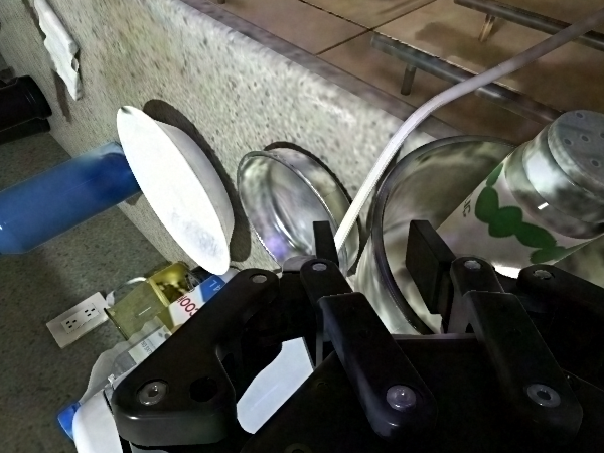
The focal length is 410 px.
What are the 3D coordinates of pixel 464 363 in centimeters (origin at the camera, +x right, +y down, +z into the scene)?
(3.6, 3.0, 8.9)

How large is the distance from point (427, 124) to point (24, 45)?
3.081 ft

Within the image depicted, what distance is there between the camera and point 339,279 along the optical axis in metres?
0.117

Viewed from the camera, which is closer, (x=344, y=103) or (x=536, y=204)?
(x=536, y=204)

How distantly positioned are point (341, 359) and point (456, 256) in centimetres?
7.4

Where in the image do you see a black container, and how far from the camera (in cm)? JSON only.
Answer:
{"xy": [13, 98], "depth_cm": 93.6}

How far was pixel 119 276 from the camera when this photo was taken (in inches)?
35.00

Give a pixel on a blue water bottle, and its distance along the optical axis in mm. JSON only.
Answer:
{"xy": [16, 219], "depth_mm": 600}

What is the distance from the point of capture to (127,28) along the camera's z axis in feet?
1.424

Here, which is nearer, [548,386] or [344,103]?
[548,386]

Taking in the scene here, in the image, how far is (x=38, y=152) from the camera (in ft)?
3.829

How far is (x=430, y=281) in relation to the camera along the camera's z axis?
14.3 centimetres

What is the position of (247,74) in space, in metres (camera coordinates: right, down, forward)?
(-0.042, -0.116, 0.318)

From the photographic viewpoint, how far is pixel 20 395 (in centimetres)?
71.1

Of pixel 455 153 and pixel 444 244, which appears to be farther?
pixel 455 153

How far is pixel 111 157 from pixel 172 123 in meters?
0.262

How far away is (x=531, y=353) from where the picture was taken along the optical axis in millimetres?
82

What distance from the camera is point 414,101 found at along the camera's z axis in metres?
0.325

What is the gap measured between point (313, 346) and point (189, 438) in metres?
0.055
